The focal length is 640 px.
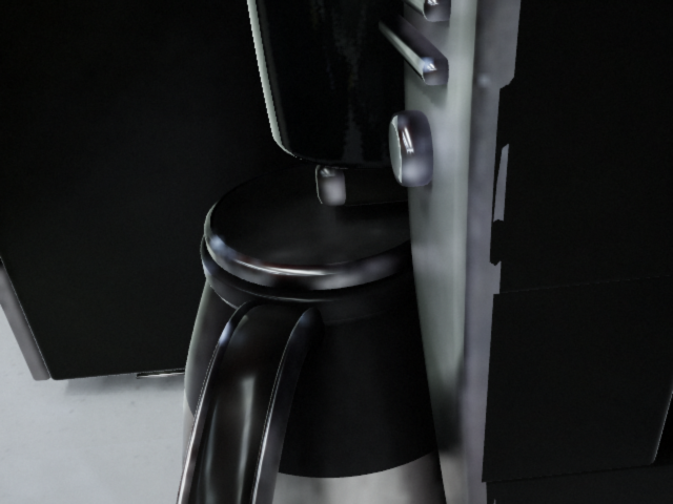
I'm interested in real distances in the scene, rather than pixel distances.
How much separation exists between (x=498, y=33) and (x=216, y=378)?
11.5 centimetres

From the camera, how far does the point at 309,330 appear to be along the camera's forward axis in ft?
0.58

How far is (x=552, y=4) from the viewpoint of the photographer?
0.09 m

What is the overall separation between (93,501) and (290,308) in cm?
26.5

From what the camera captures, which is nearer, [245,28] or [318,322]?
[318,322]

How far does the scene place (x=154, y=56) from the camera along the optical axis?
12.68 inches

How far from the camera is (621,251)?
111 millimetres

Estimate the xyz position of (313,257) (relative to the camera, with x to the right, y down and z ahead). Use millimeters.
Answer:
(-7, 2, 189)

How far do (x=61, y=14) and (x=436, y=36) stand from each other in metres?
0.26

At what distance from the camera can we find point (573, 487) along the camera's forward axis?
143mm

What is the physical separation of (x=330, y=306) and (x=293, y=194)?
5.4cm

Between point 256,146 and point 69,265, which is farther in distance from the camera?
point 69,265

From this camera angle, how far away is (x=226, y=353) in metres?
0.17

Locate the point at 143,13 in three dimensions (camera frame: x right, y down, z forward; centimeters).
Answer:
(-9.4, -11.6, 31.1)

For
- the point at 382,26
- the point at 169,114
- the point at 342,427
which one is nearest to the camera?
the point at 382,26

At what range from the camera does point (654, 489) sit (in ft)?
0.47

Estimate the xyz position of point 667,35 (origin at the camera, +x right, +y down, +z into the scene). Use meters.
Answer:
(0.048, -0.031, 0.093)

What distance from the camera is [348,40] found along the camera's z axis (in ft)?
0.52

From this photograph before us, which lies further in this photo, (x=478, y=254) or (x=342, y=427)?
(x=342, y=427)

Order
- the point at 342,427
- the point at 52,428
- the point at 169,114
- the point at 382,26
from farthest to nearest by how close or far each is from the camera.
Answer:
the point at 52,428 → the point at 169,114 → the point at 342,427 → the point at 382,26

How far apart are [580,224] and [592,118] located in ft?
0.06

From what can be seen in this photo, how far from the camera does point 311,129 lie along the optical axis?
0.577 feet

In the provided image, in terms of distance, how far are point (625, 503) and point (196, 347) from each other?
14.2 centimetres
